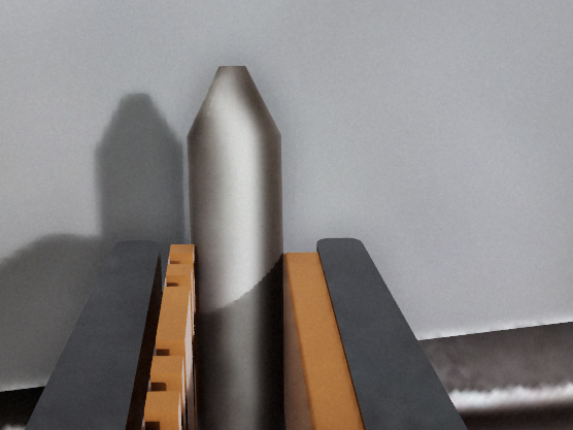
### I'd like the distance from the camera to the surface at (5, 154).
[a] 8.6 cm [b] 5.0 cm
a

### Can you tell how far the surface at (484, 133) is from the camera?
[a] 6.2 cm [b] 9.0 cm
b

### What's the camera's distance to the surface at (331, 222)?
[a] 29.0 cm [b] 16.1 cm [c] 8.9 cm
c

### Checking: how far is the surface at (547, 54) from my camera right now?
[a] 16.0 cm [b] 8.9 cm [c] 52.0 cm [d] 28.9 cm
b

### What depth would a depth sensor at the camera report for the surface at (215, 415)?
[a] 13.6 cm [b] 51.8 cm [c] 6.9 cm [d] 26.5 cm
c

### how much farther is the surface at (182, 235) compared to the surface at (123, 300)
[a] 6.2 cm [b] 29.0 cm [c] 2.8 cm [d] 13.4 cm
c

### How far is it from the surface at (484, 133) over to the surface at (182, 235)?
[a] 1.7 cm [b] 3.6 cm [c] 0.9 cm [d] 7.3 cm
b

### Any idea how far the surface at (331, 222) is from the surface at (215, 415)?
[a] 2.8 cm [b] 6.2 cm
a

